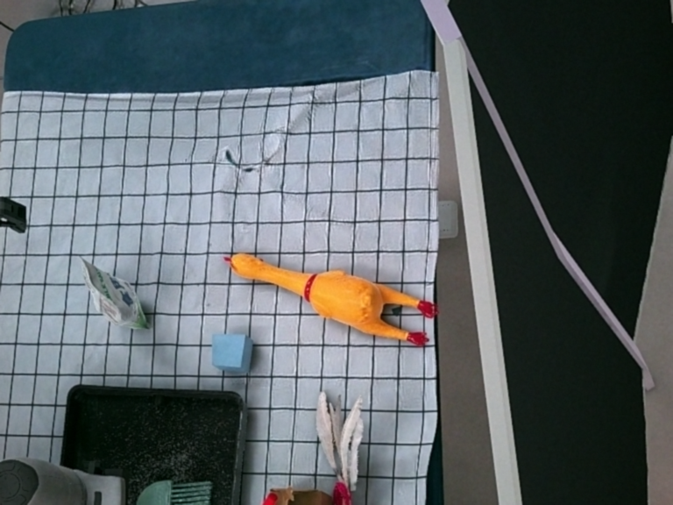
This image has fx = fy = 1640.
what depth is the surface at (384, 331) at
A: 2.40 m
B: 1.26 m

A

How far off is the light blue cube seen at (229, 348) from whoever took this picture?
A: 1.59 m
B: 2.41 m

B

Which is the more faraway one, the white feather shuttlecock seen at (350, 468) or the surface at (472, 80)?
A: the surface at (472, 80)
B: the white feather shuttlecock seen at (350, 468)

B

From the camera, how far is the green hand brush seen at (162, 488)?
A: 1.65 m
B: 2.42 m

B

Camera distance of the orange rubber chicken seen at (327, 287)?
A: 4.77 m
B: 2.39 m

B

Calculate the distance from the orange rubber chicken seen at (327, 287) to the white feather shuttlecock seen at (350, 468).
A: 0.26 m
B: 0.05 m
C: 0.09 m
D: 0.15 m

A

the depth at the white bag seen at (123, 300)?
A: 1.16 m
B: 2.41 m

B

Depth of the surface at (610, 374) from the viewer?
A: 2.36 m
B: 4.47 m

A

